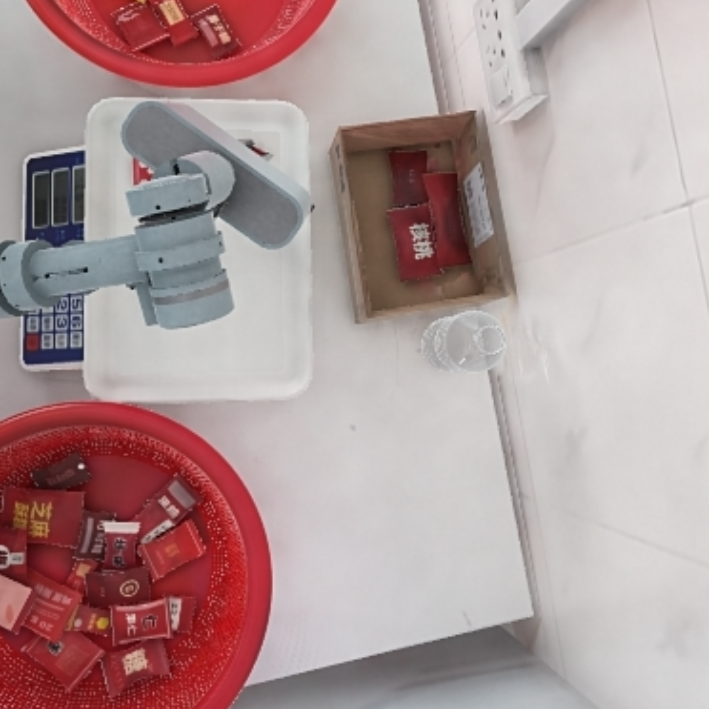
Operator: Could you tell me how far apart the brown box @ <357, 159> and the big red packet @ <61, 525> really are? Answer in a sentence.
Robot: From the brown box @ <357, 159> to the big red packet @ <61, 525> it is 50.4 cm.
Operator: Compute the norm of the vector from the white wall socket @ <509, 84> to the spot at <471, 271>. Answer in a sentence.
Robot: Measured in 3D, the distance from the white wall socket @ <509, 84> to the spot at <471, 271> is 28.3 cm.
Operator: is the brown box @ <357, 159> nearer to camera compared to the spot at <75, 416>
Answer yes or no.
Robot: no
